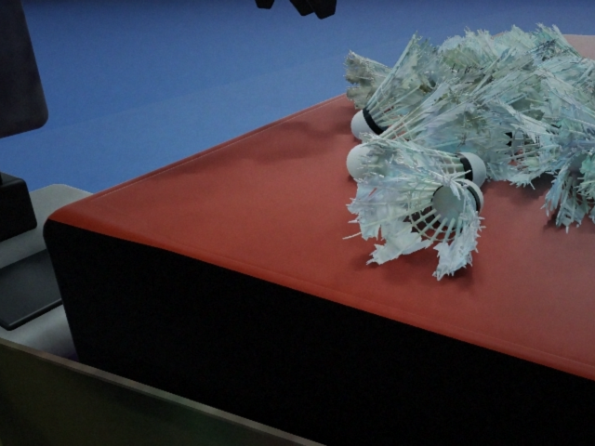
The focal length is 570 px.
Estimate the distance that separates point (177, 262) and point (354, 350). Use mm. Digits only. Answer: 111
Judging by depth only, is the white shuttlecock at (365, 81) nearer to the viewer than point (151, 355)? Reply YES or NO. Answer: NO.
For point (58, 124) and point (127, 307), whose distance to the camera is larger? Answer: point (58, 124)
So how far is the white shuttlecock at (365, 81) from point (127, 307) in mm? Digits only. Answer: 335
